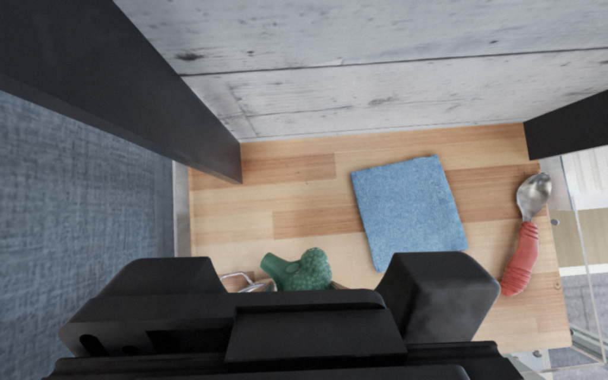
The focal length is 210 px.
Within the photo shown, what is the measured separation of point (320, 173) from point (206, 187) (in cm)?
12.5

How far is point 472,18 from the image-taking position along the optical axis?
0.093 meters

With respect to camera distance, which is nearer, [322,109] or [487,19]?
[487,19]

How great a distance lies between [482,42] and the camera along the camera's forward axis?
0.108 meters

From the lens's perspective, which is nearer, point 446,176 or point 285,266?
point 285,266

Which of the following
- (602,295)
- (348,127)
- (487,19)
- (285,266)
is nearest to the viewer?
(487,19)

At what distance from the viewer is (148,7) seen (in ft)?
0.251

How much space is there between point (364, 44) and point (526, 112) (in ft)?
0.722

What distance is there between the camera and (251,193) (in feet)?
0.748

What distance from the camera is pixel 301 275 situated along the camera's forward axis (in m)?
0.135

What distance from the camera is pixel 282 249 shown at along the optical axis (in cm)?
22.3

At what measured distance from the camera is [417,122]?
213 mm

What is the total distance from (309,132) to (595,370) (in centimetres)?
127.8

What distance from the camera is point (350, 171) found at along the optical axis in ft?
0.760

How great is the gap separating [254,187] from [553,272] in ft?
1.094

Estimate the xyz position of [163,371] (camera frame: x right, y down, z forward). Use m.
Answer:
(-0.024, 0.031, 0.036)

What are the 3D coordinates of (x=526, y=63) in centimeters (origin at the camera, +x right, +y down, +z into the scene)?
(13.6, -7.7, 12.8)
